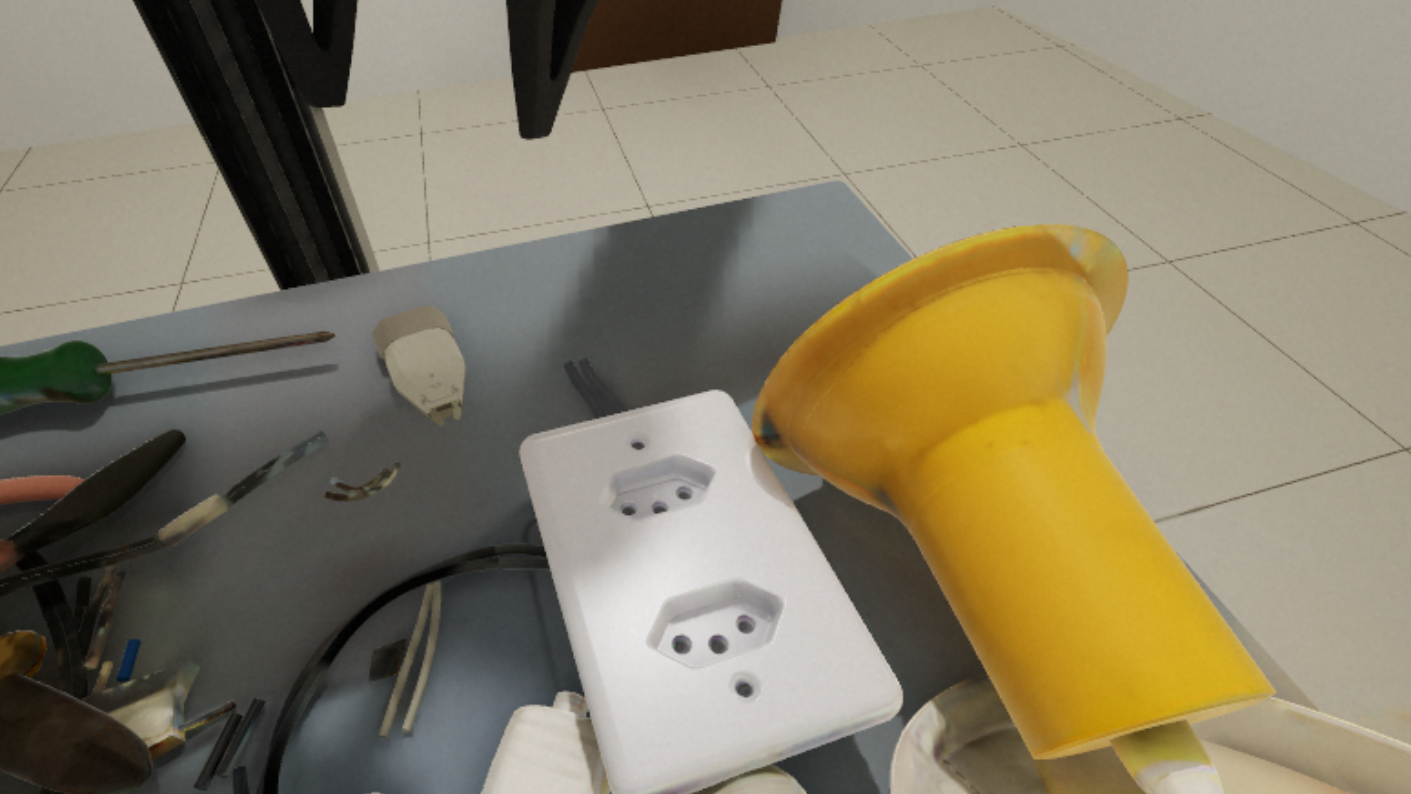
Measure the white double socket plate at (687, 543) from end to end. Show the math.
Actual size ≈ 11.4 cm
Opposite edges: (664, 402), (763, 766)
Size in pixels = √((763 - 664)² + (766 - 402)²) = 377 px
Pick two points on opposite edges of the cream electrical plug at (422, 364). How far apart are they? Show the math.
Actual size ≈ 3.0 cm
Opposite edges: (391, 377), (458, 350)
Size in pixels = √((458 - 391)² + (377 - 350)²) = 72 px
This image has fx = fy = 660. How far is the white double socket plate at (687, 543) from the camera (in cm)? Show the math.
Distance from the camera = focal length · actual size / size in pixels = 660 · 11.4 / 377 = 20.0 cm
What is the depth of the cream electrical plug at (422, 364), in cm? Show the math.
Distance from the camera = focal length · actual size / size in pixels = 660 · 3.0 / 72 = 27.5 cm
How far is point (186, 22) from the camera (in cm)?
54.9
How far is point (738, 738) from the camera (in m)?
0.158
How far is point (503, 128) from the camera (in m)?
1.939
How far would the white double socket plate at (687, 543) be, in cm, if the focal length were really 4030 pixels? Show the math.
Distance from the camera = focal length · actual size / size in pixels = 4030 · 11.4 / 377 = 121.9 cm
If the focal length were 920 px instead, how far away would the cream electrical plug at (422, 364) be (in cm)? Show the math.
Distance from the camera = focal length · actual size / size in pixels = 920 · 3.0 / 72 = 38.3 cm
